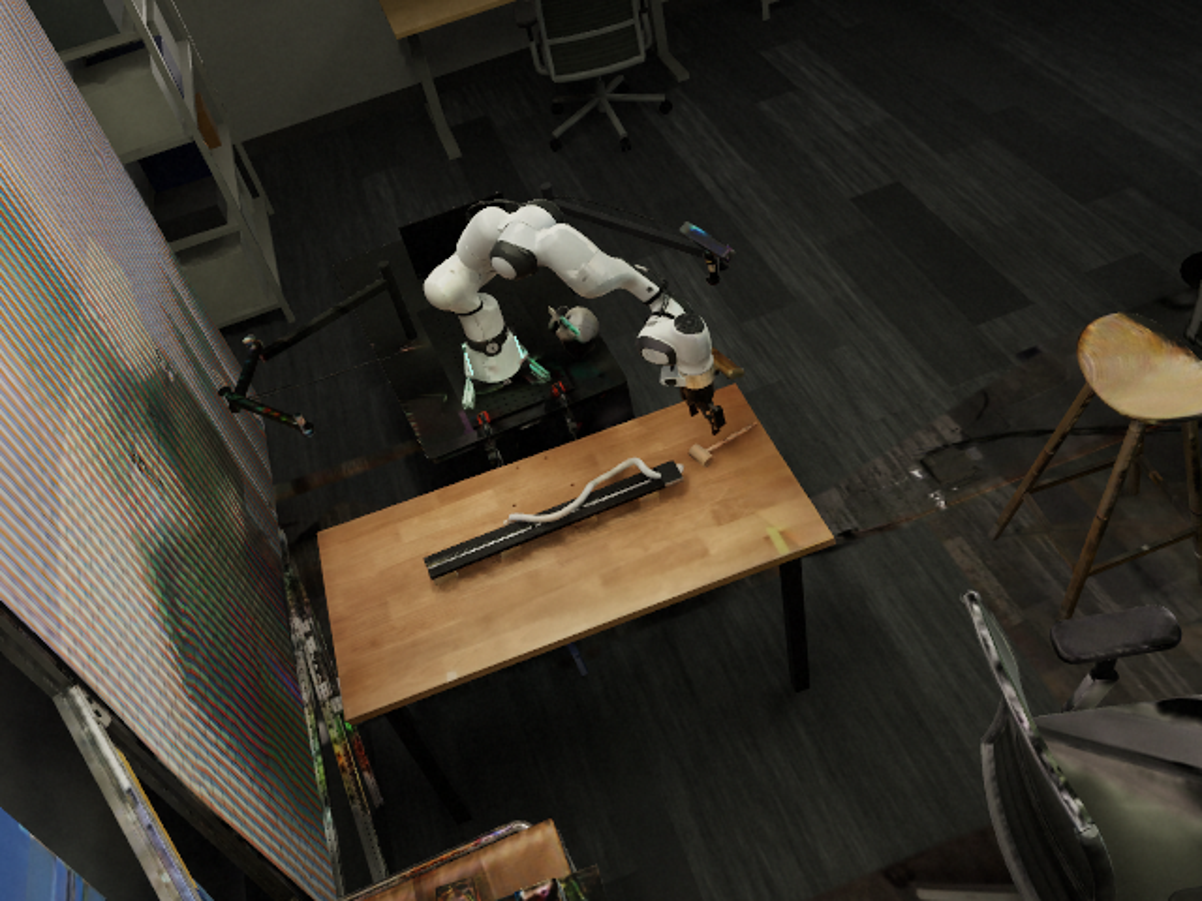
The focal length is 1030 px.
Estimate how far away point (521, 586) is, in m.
2.50
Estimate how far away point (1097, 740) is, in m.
2.25
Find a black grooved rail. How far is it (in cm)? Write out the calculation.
Location: (494, 545)
Edge pixels: (428, 572), (683, 470)
Apparent size = √((683 − 428)² + (572 − 470)²) = 275 px
Physical size ≈ 67.7 cm
Depth = focal length × physical size / apparent size = 1030 × 67.7 / 275 = 253.6 cm
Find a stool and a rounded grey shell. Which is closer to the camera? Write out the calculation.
Stool: at (1150, 365), depth ≈ 257.2 cm
Rounded grey shell: at (575, 340), depth ≈ 288.8 cm
Compare the depths: 257.2 < 288.8
Closer to the camera: stool
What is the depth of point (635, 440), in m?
2.77
